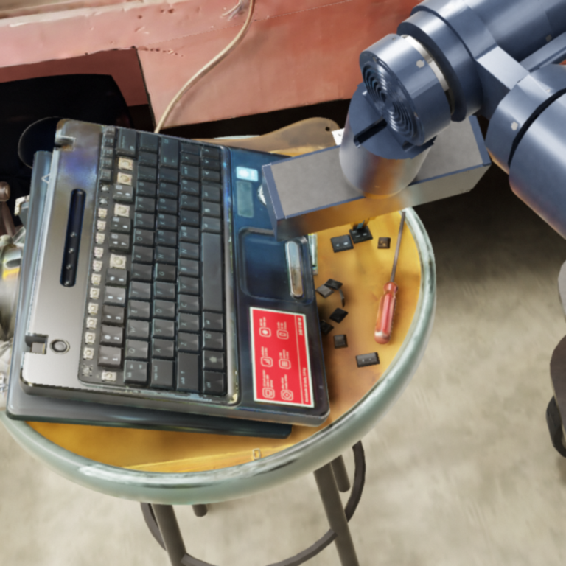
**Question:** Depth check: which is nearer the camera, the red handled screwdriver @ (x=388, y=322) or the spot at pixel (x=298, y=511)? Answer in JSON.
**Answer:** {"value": "red handled screwdriver @ (x=388, y=322)"}

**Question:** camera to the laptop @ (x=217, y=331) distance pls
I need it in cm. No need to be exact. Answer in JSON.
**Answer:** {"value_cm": 73}

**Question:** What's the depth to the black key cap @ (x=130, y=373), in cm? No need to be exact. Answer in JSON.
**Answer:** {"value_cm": 68}

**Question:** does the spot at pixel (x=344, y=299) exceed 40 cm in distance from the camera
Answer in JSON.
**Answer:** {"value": true}

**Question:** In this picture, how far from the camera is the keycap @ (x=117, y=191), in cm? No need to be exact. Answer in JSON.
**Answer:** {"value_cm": 80}

